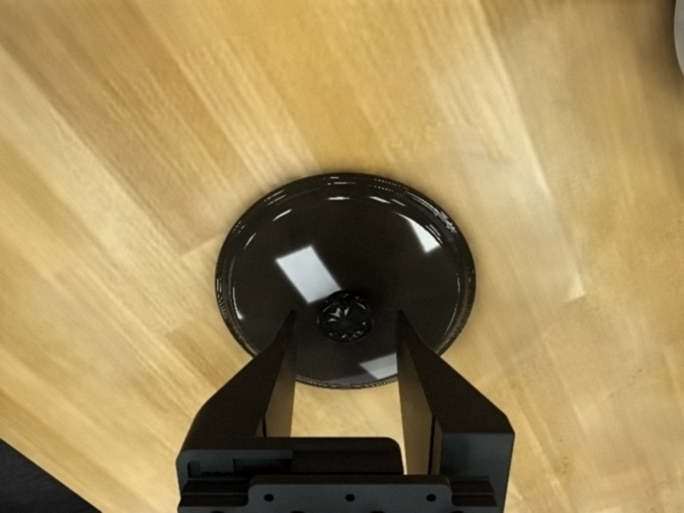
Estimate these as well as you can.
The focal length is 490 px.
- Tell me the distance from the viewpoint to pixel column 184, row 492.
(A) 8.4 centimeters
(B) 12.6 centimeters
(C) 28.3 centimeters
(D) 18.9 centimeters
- B
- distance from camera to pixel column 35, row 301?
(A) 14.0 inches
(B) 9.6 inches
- B
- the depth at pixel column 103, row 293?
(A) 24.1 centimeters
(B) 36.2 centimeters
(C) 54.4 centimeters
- A
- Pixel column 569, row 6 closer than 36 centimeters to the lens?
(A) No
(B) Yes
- B
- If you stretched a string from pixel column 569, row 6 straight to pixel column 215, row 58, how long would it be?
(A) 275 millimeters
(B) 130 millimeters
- B
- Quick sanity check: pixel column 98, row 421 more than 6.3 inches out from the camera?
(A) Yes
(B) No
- A
